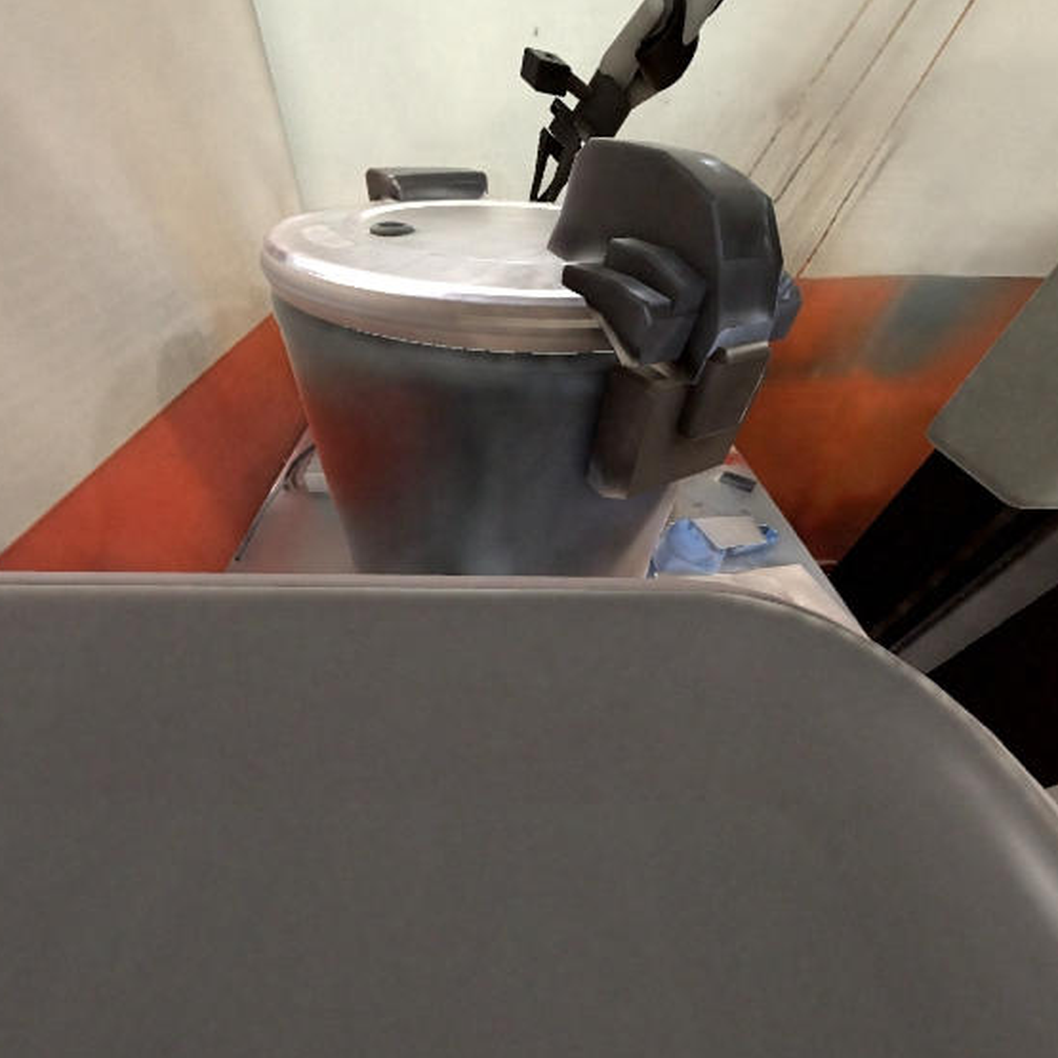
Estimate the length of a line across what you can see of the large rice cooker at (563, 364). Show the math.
Physical span ≈ 31.5 cm
Endpoints: (301, 401), (786, 333)
Span in pixels = √((786 - 301)² + (401 - 333)²) = 490 px
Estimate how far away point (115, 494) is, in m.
0.398
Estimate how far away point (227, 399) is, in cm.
56.7
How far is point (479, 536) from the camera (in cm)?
32.4
